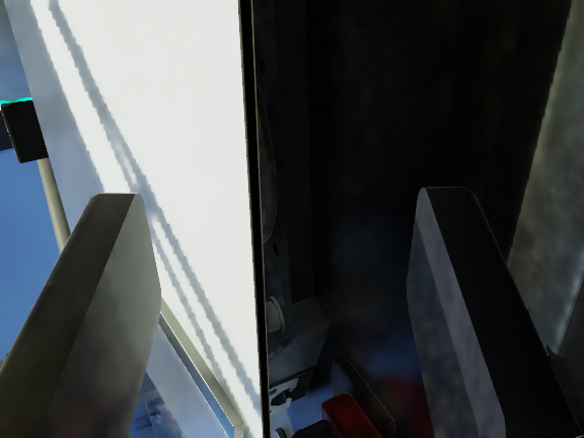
<question>From where this photo was taken, how far away is the point at column 485, row 196? Round it. Tell me briefly.</question>
<answer>12 cm or so.</answer>
<question>Distance between the point at column 277, row 52 and the point at column 124, row 223 please
Round it. Tell me briefly.</question>
<answer>Roughly 12 cm.</answer>
<question>Which object lies further away from the lens, the point at column 506, row 334 or the point at column 71, row 5? Tell me briefly.</question>
<answer>Probably the point at column 71, row 5.</answer>
<question>Which is at less depth: the point at column 277, row 52 or the point at column 124, row 223? Answer in a sentence.</question>
<answer>The point at column 124, row 223 is nearer the lens.</answer>
<question>Could you estimate how far the point at column 85, row 214 is from the camera? Round it. Answer in a sentence.</question>
<answer>The depth is 7 cm.</answer>
<question>camera to the point at column 241, row 24 distance pls
Round it. Answer in a sentence.</question>
<answer>The point at column 241, row 24 sits about 9 cm away.</answer>
